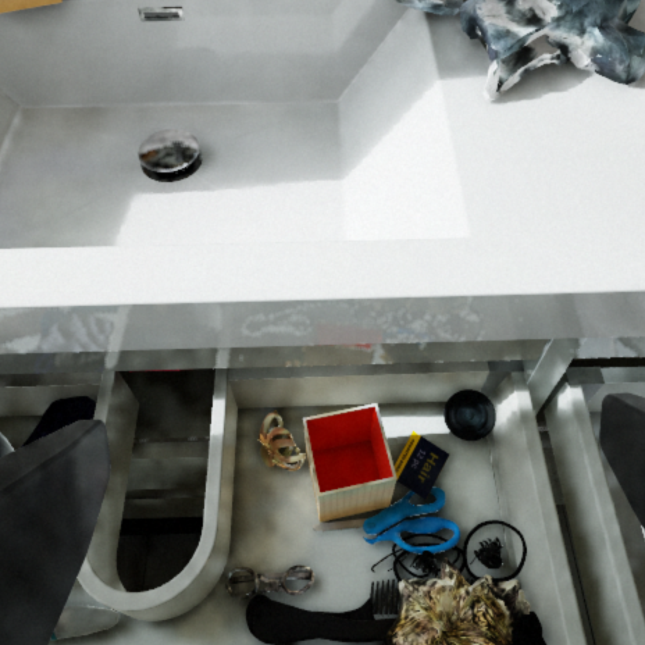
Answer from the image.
[request] Which is the more distant of the spot at pixel (x=617, y=57) and the spot at pixel (x=116, y=24)?
[reply] the spot at pixel (x=116, y=24)
[request] Which is the more distant of the spot at pixel (x=177, y=330) and the small dark packet at pixel (x=421, y=464)?
[reply] the small dark packet at pixel (x=421, y=464)
[request] Which is the more distant of the spot at pixel (x=505, y=599) and the spot at pixel (x=166, y=551)?
[reply] the spot at pixel (x=166, y=551)
